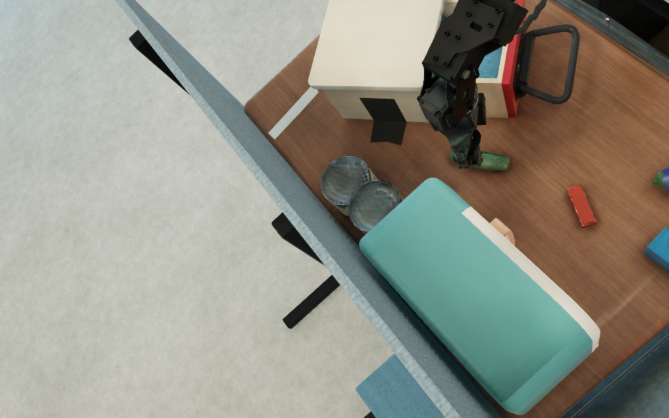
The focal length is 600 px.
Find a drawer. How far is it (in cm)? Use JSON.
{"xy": [512, 80], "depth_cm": 68.1}
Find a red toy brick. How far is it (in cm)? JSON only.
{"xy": [583, 215], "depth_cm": 66.0}
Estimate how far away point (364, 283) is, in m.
0.491
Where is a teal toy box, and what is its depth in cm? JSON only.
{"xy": [496, 315], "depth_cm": 52.1}
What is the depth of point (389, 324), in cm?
43.0
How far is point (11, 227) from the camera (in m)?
1.949
